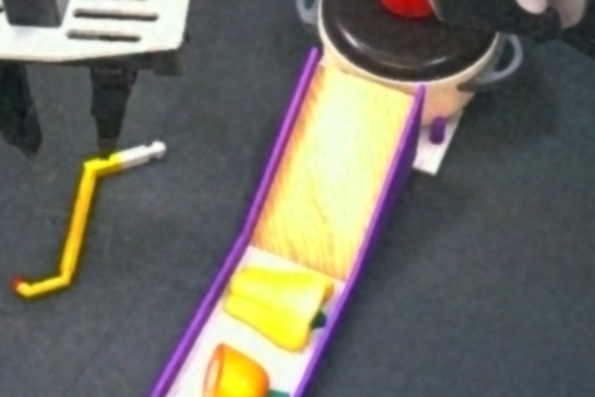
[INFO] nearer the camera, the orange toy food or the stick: The orange toy food.
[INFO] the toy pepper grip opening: 0.041 m.
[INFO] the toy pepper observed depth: 0.630 m.
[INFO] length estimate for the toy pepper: 0.058 m.
